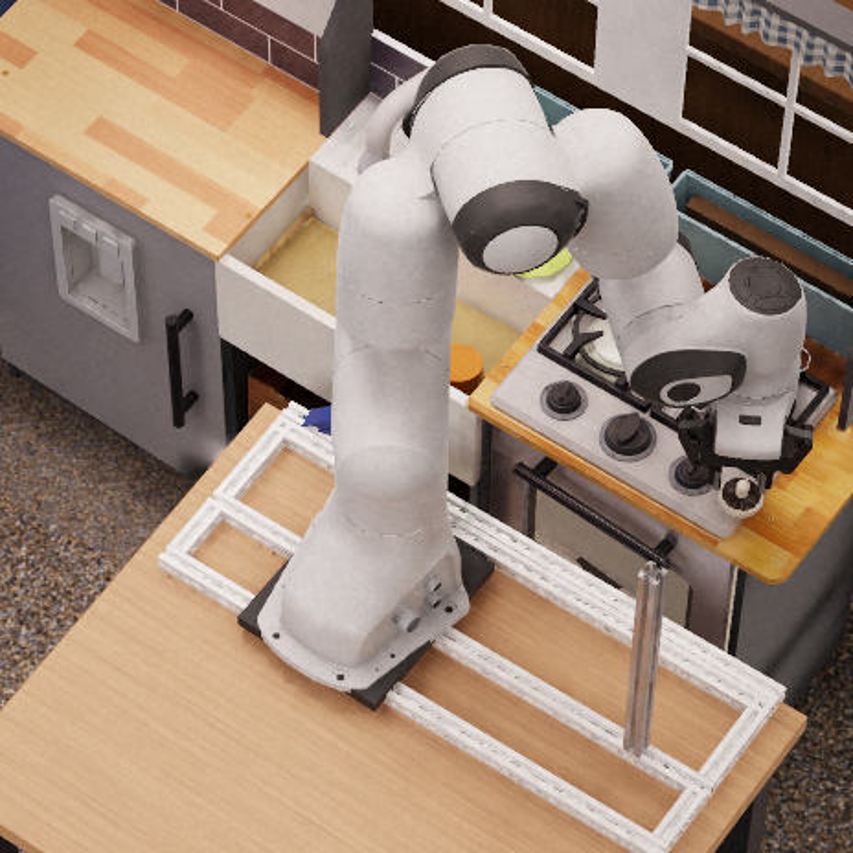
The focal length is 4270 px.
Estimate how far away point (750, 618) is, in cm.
446.1
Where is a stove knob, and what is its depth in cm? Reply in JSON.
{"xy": [625, 427], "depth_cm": 436.6}
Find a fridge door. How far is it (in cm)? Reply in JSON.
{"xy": [114, 285], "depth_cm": 481.7}
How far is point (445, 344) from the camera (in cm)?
400.1
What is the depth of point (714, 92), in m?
4.517
